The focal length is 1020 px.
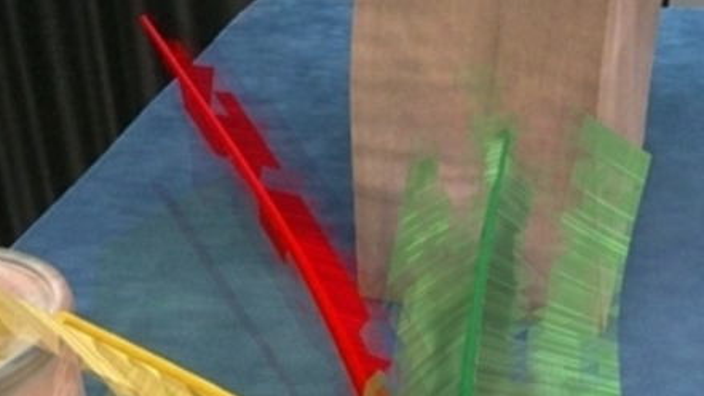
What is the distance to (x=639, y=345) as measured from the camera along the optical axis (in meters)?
0.409

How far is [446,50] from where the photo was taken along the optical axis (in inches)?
15.55

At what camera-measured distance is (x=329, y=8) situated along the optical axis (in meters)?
0.831

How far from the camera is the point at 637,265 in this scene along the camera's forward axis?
0.466 m

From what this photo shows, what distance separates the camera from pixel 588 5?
1.206ft

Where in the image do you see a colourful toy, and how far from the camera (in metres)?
[272, 353], 0.125 metres
